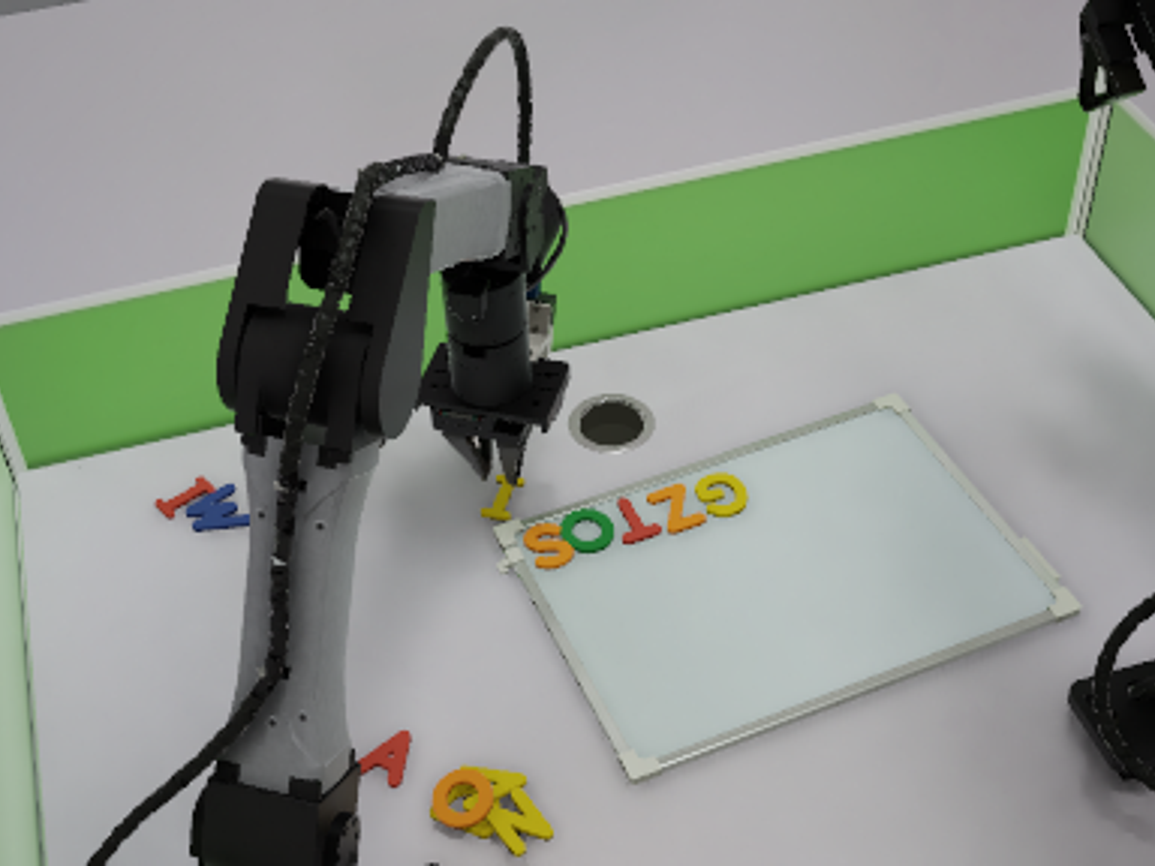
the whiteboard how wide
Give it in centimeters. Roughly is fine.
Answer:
about 34 centimeters
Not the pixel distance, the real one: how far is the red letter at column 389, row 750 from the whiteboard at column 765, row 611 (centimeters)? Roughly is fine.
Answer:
about 28 centimeters
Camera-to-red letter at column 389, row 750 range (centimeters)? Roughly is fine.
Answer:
about 112 centimeters
